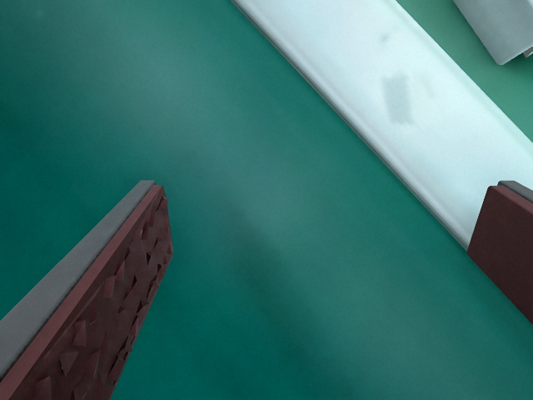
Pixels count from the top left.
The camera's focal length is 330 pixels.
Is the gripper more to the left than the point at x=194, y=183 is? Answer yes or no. No
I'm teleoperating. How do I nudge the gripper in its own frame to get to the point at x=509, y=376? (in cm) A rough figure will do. It's 7 cm to the right, 7 cm down and 1 cm forward in the gripper's frame.
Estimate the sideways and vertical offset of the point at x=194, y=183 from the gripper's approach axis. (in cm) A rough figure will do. The alignment correction needed for the point at x=194, y=183 in gripper coordinates is 4 cm to the left and 1 cm down.
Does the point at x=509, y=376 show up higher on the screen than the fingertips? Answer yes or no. No.
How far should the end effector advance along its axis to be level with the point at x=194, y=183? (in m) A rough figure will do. That'd be 0.05 m.
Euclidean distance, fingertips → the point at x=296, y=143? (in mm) Close to 50 mm.
